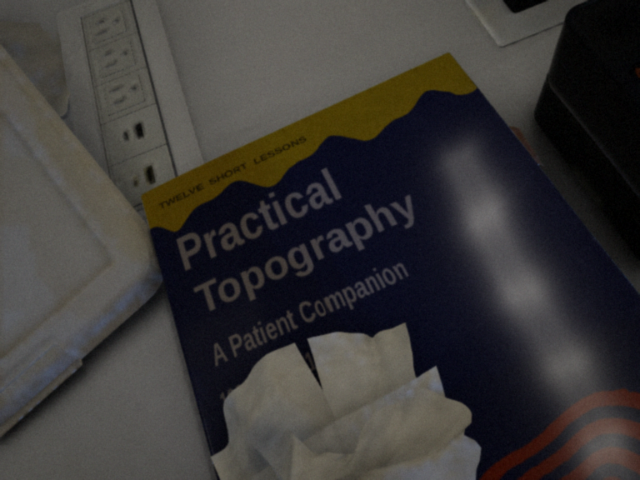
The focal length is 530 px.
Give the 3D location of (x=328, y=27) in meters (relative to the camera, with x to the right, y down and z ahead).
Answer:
(0.006, -0.147, 0.366)

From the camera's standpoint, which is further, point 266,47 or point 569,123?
point 266,47

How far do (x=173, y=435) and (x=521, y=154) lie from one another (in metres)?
0.216

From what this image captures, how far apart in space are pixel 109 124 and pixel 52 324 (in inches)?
5.89

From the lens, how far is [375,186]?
25.1 cm

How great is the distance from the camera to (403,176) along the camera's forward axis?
0.251m

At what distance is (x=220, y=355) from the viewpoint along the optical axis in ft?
0.753

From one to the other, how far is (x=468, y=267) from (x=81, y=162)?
0.227 metres

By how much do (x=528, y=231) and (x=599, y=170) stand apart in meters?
0.065

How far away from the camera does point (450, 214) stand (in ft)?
0.777

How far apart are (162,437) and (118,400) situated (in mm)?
33

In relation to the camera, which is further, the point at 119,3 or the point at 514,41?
the point at 119,3

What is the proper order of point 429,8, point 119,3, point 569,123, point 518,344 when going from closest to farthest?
point 518,344 < point 569,123 < point 429,8 < point 119,3

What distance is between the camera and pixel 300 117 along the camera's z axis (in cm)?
33.6

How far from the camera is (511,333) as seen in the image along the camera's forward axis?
209mm

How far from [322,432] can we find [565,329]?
109 mm

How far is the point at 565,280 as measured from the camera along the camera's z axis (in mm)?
214

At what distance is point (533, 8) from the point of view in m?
0.338

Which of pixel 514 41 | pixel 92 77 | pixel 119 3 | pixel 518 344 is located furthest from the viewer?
pixel 119 3

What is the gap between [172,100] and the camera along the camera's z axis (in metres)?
0.359

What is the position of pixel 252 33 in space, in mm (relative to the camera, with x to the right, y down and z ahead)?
(-48, -148, 377)

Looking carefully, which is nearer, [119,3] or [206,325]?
[206,325]

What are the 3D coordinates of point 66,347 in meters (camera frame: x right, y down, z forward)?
(-0.130, 0.055, 0.270)
